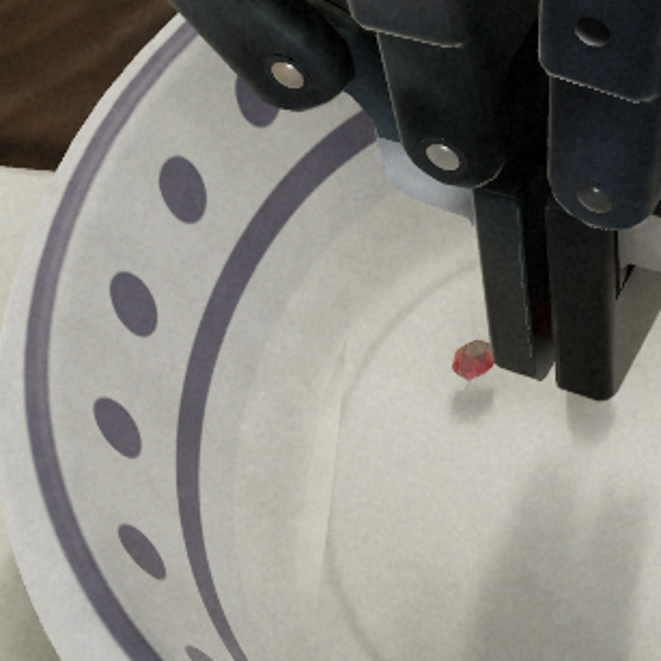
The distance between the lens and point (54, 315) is 26.0 centimeters.
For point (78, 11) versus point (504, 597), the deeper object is point (78, 11).
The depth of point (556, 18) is 20.3 centimeters.
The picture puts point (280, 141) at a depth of 29.5 centimeters.
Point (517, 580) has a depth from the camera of 27.9 centimeters.
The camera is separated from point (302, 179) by 29.8 centimeters.
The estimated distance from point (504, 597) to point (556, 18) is 9.7 centimeters.
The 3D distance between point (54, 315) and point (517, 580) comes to 6.8 centimeters.
